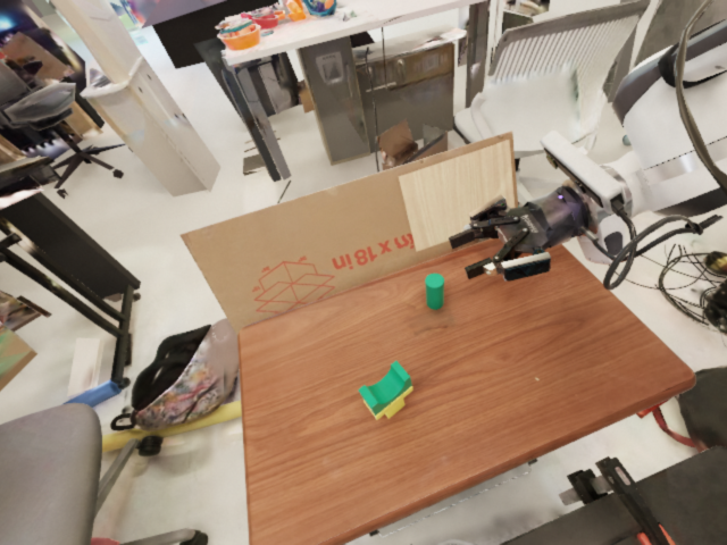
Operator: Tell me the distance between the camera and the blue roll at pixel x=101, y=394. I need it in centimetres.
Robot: 137.9 centimeters.
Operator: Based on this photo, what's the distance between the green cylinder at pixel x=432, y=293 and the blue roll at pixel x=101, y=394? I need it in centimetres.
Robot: 148.5 centimeters.
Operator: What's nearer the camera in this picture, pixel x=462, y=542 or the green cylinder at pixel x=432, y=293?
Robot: Pixel x=462, y=542.
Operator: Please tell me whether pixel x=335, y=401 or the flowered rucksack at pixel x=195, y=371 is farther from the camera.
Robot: The flowered rucksack at pixel x=195, y=371.
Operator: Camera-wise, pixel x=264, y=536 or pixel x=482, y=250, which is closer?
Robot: Pixel x=264, y=536.
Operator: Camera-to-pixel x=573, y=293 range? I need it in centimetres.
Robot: 52.1 centimeters.
